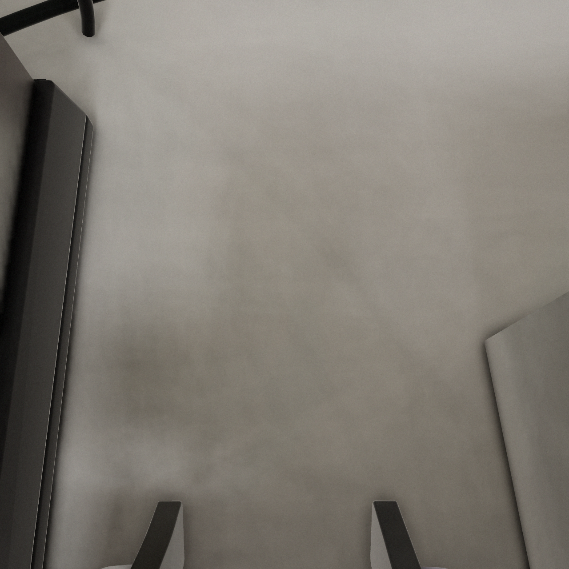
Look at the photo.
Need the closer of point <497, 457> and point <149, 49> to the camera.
point <497, 457>
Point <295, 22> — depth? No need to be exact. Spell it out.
twenty-six centimetres
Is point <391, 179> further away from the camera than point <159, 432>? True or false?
true
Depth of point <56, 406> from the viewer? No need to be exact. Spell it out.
twenty centimetres
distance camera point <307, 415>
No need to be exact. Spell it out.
twenty centimetres
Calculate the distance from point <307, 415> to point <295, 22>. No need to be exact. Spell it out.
nineteen centimetres
